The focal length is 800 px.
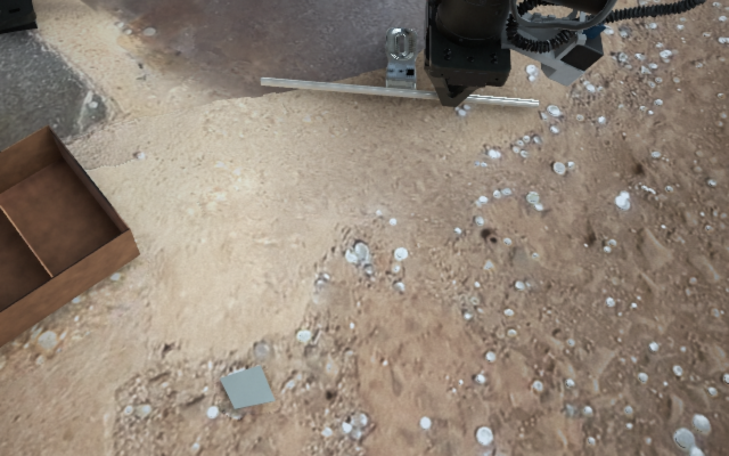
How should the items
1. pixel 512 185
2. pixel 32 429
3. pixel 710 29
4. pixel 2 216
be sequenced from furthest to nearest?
pixel 710 29, pixel 512 185, pixel 2 216, pixel 32 429

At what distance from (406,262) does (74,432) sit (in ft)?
0.94

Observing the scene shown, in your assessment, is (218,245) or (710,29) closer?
(218,245)

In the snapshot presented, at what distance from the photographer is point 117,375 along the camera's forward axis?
1.960 ft

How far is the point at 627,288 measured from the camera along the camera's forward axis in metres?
0.66

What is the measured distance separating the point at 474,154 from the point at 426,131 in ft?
0.16

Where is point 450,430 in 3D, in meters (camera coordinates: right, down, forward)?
(0.064, 0.150, 0.591)

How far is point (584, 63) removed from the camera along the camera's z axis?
67.5 cm

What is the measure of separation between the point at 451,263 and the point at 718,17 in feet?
1.40

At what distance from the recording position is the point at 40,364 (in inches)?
23.36

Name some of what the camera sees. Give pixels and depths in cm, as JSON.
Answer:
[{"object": "small grey sheet scrap", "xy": [254, 385], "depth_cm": 60.0}, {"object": "silver bolt latch", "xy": [400, 76], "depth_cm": 75.3}]

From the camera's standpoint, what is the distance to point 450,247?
0.68 m

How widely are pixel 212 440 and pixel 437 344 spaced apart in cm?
18.7

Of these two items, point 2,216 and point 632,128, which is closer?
point 2,216

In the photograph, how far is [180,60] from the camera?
77.6 cm

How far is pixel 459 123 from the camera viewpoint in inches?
29.45

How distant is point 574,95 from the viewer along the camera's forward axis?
77.7 cm

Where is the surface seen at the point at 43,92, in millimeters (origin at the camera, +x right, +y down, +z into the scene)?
(-288, -121, 716)
